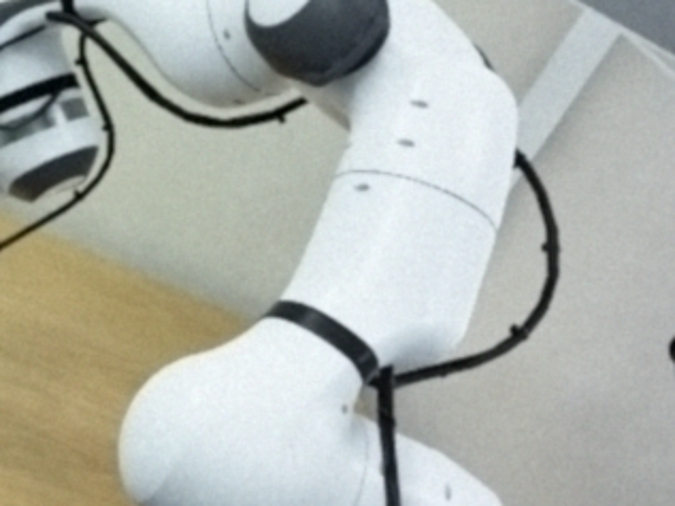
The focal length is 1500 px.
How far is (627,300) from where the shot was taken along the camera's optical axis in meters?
1.77

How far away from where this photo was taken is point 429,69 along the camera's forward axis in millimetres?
967

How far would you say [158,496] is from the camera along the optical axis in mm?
856

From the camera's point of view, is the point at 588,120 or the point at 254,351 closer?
the point at 254,351

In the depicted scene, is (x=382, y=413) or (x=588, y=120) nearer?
(x=382, y=413)

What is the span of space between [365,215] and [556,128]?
45.83 inches

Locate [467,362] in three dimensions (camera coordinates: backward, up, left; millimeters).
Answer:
(-981, -70, -83)

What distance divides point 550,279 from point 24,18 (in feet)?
1.69

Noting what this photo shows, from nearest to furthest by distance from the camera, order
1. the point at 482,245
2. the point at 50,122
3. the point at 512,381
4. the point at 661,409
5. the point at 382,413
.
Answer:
the point at 382,413 → the point at 482,245 → the point at 50,122 → the point at 661,409 → the point at 512,381

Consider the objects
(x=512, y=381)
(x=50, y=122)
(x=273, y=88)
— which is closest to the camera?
(x=273, y=88)

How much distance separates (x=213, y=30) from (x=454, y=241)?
31.4cm

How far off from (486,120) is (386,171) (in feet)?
0.24

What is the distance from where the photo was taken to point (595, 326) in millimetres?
1807

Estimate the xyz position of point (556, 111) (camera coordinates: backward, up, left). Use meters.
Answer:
(-2.056, 0.191, -0.295)

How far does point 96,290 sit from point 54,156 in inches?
24.09

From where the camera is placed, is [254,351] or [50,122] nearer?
[254,351]

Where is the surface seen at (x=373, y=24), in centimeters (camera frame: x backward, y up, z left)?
(-97.8, 14.9, -2.4)

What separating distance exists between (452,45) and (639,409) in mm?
745

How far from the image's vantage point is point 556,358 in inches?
72.69

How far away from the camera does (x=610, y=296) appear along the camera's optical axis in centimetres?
180.5

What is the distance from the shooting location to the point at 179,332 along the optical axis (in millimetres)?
1916

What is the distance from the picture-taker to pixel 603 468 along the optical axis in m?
1.69

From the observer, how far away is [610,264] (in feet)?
6.00
